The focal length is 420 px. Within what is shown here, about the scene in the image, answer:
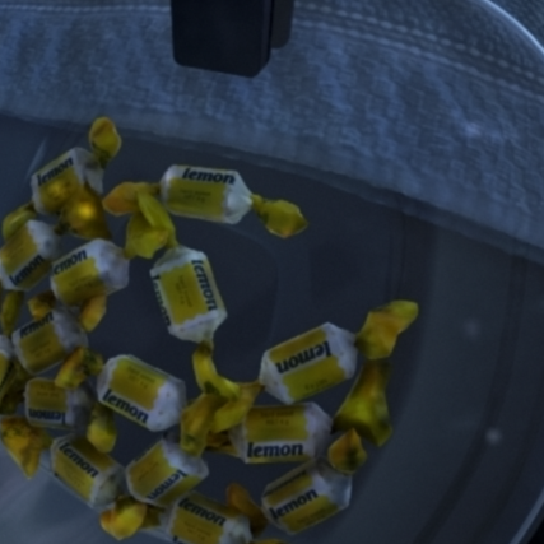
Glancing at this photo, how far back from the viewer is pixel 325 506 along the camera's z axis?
9.3 centimetres

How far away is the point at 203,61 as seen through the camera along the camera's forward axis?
0.268 feet

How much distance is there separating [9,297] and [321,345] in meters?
0.10

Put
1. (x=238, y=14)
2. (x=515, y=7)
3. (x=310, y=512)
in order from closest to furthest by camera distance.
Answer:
(x=238, y=14) < (x=310, y=512) < (x=515, y=7)

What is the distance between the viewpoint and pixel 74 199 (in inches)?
4.28

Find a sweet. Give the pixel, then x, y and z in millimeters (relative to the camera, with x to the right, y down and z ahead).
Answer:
(154, 404), at (-29, 34, 100)

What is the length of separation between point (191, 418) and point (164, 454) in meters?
0.01

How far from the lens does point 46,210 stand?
110 mm

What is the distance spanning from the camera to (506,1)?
0.12 metres

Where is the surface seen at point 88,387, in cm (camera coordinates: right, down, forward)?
(-5.2, 3.4, 11.0)

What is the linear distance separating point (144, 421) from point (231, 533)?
37 millimetres

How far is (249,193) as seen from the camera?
4.19 inches

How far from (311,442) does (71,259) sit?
0.08m

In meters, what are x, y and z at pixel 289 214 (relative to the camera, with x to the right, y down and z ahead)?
(0.004, -0.014, 0.103)

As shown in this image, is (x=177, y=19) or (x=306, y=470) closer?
(x=177, y=19)

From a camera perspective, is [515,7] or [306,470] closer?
[306,470]

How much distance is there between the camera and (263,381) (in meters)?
0.10

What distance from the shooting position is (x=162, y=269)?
0.10 m
